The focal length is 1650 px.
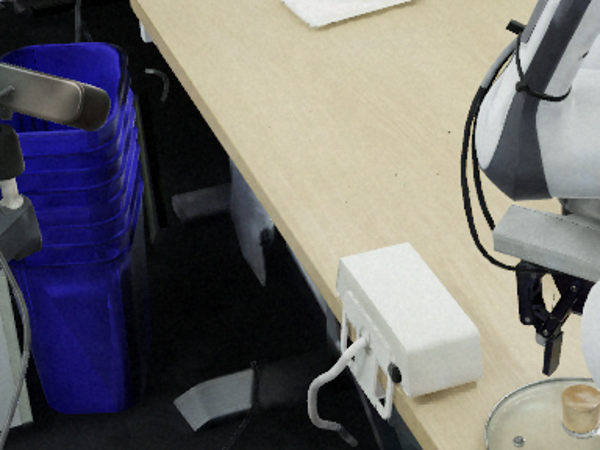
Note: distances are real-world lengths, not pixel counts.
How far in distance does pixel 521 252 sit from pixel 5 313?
1.38 meters

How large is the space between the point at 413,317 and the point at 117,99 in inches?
40.18

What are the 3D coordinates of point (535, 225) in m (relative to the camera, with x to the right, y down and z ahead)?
(0.186, 0.001, 1.306)

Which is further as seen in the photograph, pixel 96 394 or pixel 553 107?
pixel 96 394

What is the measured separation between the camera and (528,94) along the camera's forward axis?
45.42 inches

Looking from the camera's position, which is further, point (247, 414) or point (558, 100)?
point (247, 414)

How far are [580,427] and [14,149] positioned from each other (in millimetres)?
587

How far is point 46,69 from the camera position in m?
2.64

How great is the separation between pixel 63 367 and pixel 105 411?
4.46 inches

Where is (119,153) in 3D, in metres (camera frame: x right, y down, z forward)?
(-0.269, -0.106, 2.461)

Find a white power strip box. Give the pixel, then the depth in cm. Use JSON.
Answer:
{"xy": [397, 299], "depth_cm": 158.4}

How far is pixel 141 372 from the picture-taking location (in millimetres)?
2705

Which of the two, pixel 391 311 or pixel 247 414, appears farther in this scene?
pixel 247 414

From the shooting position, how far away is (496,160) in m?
1.20

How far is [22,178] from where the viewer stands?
2.44 meters

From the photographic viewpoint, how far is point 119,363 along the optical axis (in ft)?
8.68

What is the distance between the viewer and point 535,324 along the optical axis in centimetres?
143.4

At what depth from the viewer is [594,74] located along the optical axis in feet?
3.97
